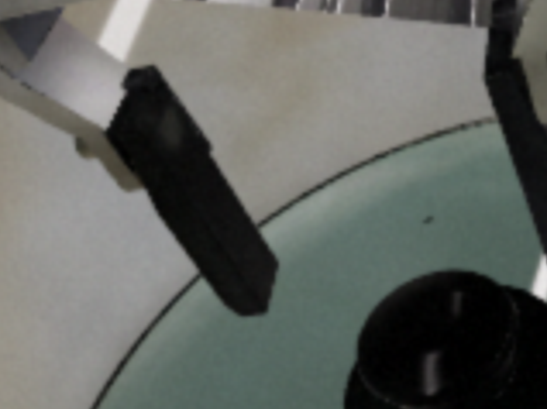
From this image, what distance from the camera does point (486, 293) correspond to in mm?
225

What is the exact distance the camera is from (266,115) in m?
0.42

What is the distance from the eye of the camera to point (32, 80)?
0.652 feet

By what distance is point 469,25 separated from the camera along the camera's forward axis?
46.3 cm

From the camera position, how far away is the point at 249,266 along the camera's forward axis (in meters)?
0.23

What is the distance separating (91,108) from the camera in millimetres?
203
